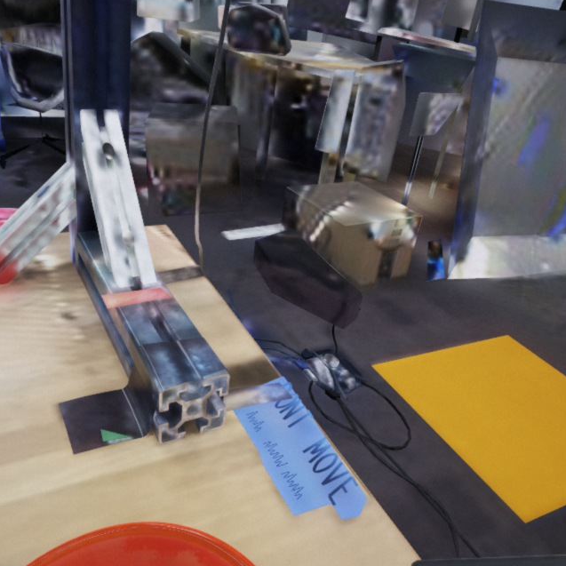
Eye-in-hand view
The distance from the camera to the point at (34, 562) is 15.4cm.
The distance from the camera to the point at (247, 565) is 14.0cm.
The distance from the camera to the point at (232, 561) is 14.2cm.
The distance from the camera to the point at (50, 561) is 15.4cm.
